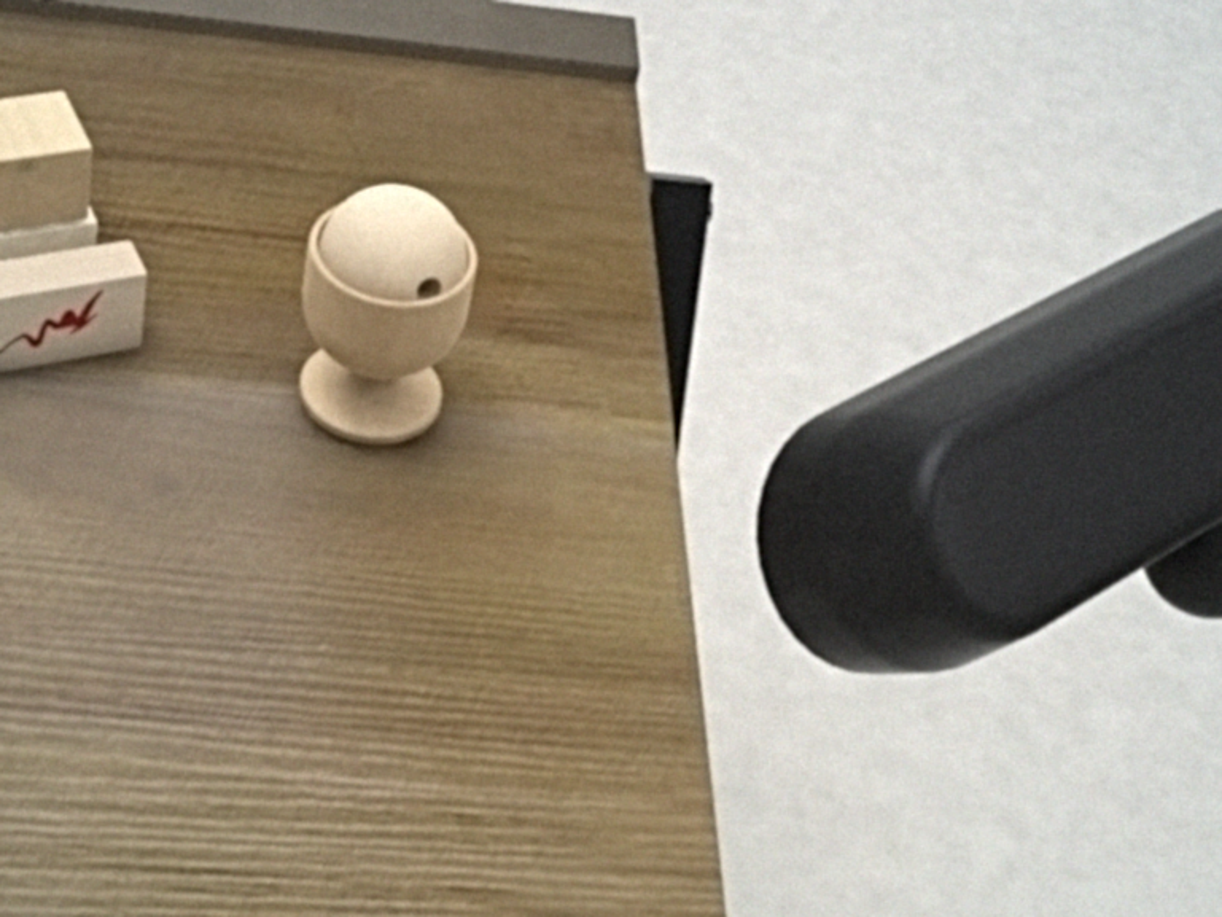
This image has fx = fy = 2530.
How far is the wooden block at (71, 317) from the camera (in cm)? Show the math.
Actual span: about 3.3 cm
Opposite edges: (61, 251), (78, 357)
Apparent span = sqrt((78 - 61)^2 + (357 - 251)^2) = 107 px
Depth = focal length * actual span / apparent span = 2530 * 3.3 / 107 = 78.0 cm
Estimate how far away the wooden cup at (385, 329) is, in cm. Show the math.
Actual span: about 4.3 cm
Opposite edges: (304, 314), (454, 342)
Apparent span = sqrt((454 - 304)^2 + (342 - 314)^2) = 153 px
Depth = focal length * actual span / apparent span = 2530 * 4.3 / 153 = 71.1 cm
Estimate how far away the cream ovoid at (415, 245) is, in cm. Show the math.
Actual span: about 4.0 cm
Opposite edges: (323, 233), (466, 253)
Apparent span = sqrt((466 - 323)^2 + (253 - 233)^2) = 144 px
Depth = focal length * actual span / apparent span = 2530 * 4.0 / 144 = 70.3 cm
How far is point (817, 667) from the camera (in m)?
1.692
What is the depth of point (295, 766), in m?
0.657
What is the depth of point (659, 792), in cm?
67.3
